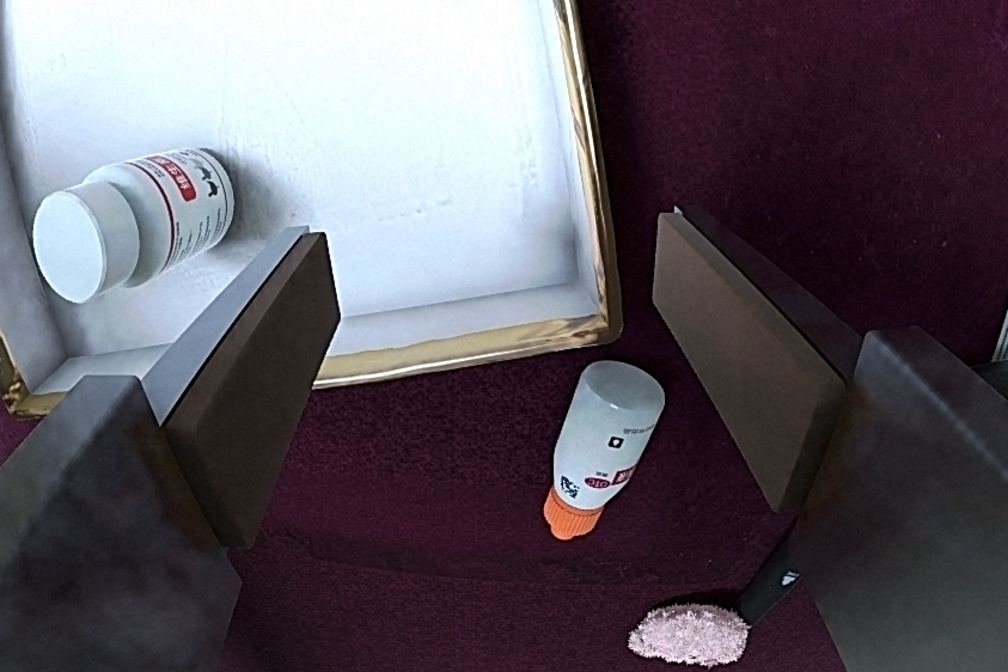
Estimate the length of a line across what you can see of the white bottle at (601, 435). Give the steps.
Physical size ~ 2.7 cm
Edges: (564, 422), (643, 450)
Size in pixels = sqrt((643 - 564)**2 + (450 - 422)**2) = 84 px
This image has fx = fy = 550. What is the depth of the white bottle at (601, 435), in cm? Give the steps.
Distance = focal length * physical size / size in pixels = 550 * 2.7 / 84 = 17.7 cm
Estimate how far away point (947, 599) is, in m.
0.024
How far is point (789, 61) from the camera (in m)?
0.146
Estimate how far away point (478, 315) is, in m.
0.161
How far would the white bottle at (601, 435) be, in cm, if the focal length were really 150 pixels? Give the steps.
Distance = focal length * physical size / size in pixels = 150 * 2.7 / 84 = 4.8 cm
